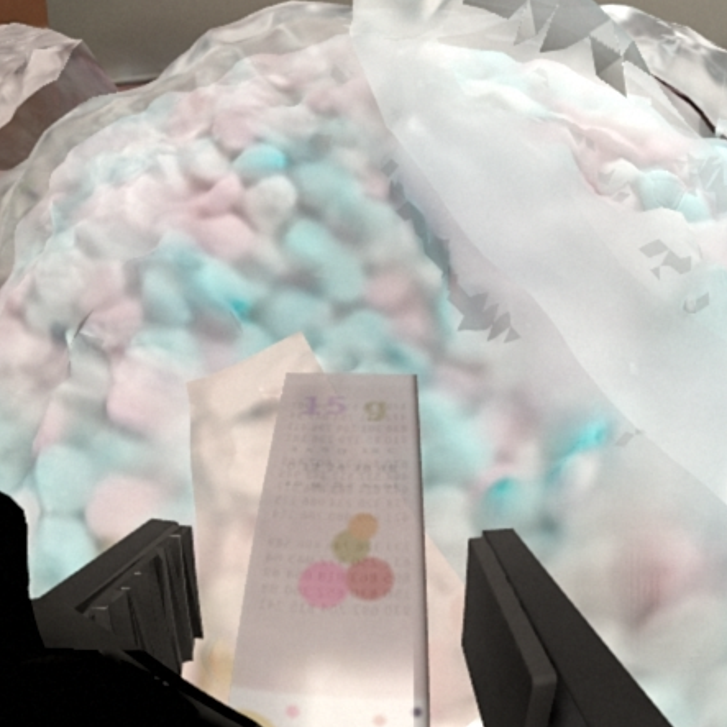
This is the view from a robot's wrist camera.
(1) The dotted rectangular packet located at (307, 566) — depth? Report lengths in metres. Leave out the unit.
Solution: 0.114
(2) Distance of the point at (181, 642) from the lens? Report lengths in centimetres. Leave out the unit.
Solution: 8.1
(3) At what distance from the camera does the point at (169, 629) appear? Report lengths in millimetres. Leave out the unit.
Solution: 76
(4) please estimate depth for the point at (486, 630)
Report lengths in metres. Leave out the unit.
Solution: 0.068
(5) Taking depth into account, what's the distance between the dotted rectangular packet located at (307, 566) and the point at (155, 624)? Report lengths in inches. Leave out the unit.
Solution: 1.9
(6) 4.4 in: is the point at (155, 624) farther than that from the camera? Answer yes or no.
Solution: no
